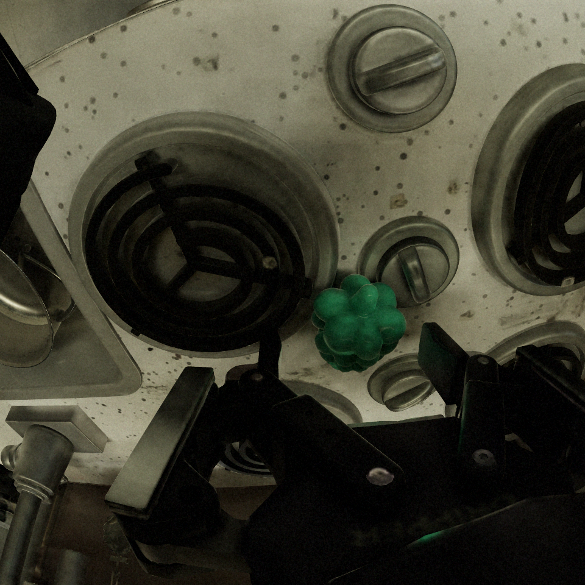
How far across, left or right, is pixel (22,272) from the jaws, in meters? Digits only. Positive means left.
0.190
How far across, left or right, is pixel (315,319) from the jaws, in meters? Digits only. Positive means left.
0.015
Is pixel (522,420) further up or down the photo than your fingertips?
down
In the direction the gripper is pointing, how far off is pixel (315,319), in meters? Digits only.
0.008
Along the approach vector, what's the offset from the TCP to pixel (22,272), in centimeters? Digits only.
3.2
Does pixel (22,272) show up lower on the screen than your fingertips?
no
